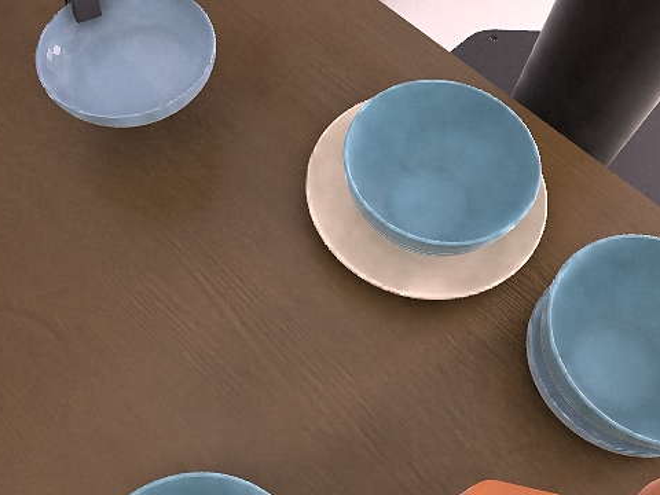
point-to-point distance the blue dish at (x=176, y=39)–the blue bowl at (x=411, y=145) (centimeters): 21
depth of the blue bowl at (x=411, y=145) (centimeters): 54
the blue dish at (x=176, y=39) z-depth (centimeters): 53
